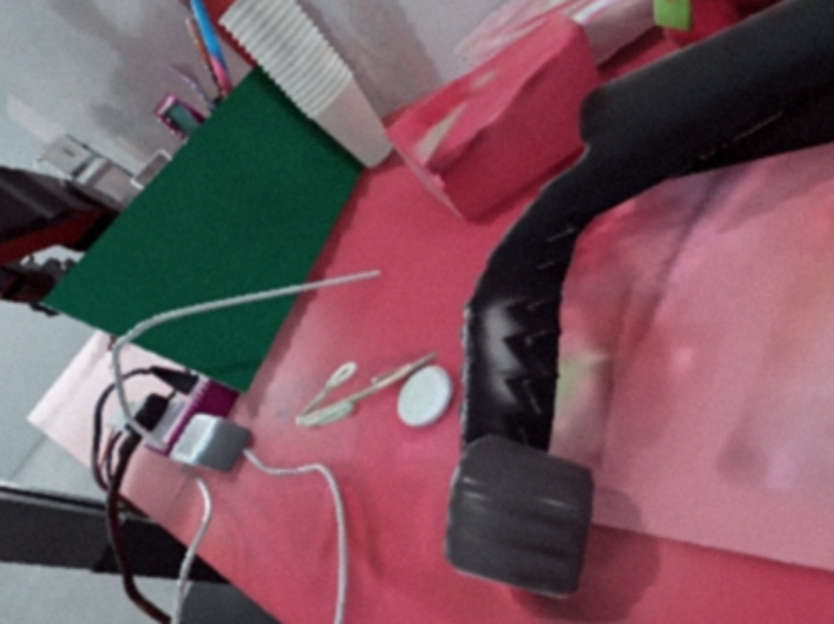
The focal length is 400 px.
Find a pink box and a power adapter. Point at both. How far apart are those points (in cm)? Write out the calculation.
Pink box: pixel (519, 89), depth: about 26.3 cm
Power adapter: pixel (219, 438), depth: about 31.6 cm
Gap in the image plane: about 33.8 cm
Depth gap = 31.6 - 26.3 = 5.3 cm
Total distance = sqrt(gap in the image plane^2 + depth gap^2) = sqrt(33.8^2 + 5.3^2) = 34.2 cm
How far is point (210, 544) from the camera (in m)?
0.290
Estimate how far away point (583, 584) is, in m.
0.152
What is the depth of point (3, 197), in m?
0.399
